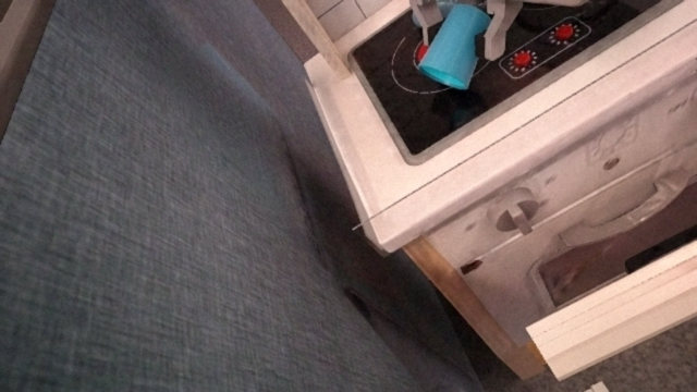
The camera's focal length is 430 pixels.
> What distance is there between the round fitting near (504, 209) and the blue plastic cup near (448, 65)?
Estimated: 12.2 centimetres.
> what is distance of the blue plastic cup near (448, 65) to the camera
Depth: 31.9 centimetres.
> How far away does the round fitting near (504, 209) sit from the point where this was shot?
The round fitting near (504, 209) sits about 34.7 centimetres away.
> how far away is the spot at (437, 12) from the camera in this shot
Around 35.0 centimetres.
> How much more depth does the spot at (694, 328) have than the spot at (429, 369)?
15.4 centimetres, approximately.
